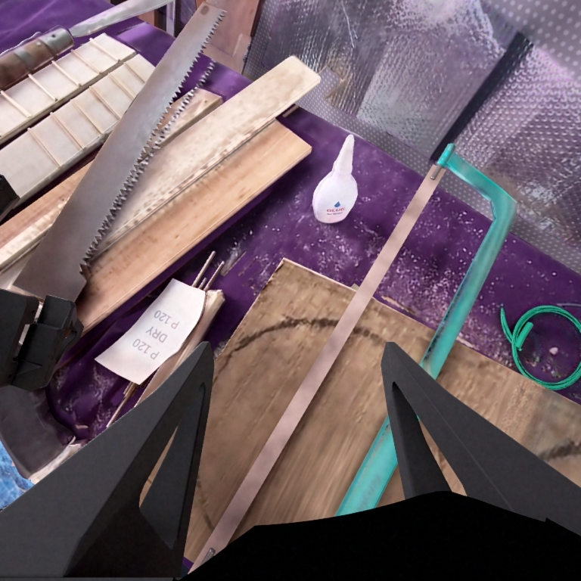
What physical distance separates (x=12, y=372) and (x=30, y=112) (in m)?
0.341

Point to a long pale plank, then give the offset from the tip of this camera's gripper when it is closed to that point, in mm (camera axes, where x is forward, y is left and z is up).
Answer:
(157,184), offset (229, 150, 143)

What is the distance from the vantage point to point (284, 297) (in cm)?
28.1

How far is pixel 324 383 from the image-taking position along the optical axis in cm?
25.9

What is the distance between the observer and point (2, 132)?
0.376 metres

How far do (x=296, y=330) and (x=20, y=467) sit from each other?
0.844ft

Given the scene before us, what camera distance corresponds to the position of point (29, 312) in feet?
0.716

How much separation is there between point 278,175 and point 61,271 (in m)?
0.250

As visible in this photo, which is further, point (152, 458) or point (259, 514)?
point (259, 514)

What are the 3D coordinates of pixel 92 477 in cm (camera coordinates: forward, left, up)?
(6.5, 4.0, -3.8)

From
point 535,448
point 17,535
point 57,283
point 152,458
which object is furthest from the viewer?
point 57,283

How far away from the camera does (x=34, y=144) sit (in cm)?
37.4

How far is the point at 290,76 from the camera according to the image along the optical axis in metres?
0.416

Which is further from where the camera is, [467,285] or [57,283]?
[57,283]

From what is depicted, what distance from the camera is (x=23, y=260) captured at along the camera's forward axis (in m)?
0.325

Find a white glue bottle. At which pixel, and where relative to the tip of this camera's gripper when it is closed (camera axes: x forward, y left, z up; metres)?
(334, 202), offset (0.197, -0.042, 0.114)

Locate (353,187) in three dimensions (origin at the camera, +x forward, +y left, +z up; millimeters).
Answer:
(314, -62, 101)

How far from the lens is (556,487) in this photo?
0.063 metres

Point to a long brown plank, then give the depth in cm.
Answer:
(156, 255), 34.1 cm

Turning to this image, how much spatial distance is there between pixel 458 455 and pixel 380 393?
0.609 feet

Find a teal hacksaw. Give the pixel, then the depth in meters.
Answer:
(230, 521), 0.233 meters

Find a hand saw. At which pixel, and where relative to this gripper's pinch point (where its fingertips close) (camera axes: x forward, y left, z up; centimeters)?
(73,234), offset (19.9, 22.4, 8.1)
